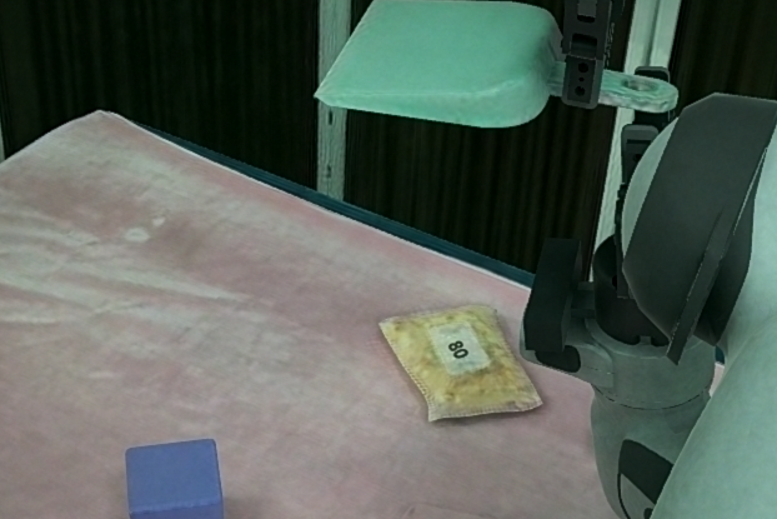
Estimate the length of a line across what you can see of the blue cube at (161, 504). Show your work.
True size ≈ 7.0 cm
Edges: (127, 508), (222, 497)
Apparent size = √((222 − 127)² + (508 − 497)²) = 96 px
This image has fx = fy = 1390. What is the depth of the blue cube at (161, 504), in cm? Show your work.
Depth = focal length × true size / apparent size = 1390 × 7.0 / 96 = 101.4 cm
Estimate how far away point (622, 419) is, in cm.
94.5
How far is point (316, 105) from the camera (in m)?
2.217
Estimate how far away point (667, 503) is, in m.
0.485
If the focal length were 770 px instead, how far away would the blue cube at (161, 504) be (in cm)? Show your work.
Depth = focal length × true size / apparent size = 770 × 7.0 / 96 = 56.1 cm
